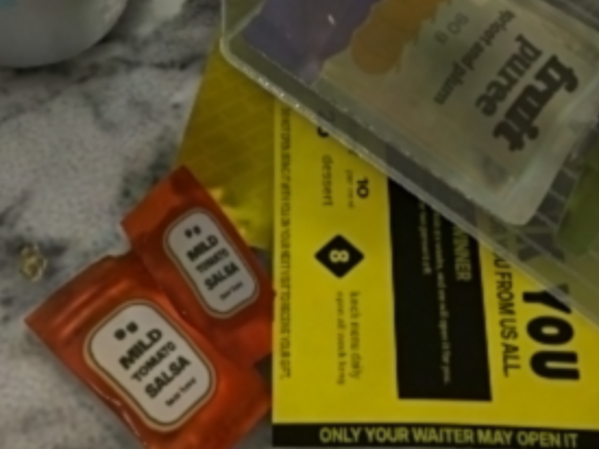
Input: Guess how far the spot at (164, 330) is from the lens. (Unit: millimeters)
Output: About 296mm
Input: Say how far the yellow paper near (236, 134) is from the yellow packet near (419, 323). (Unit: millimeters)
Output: About 85mm
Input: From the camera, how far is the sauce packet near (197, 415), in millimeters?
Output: About 285mm
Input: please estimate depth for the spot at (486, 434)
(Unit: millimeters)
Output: About 289mm
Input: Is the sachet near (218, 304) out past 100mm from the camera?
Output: Yes
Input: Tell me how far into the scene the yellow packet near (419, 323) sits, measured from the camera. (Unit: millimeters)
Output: About 305mm
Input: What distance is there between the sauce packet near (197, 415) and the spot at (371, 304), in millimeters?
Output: About 62mm
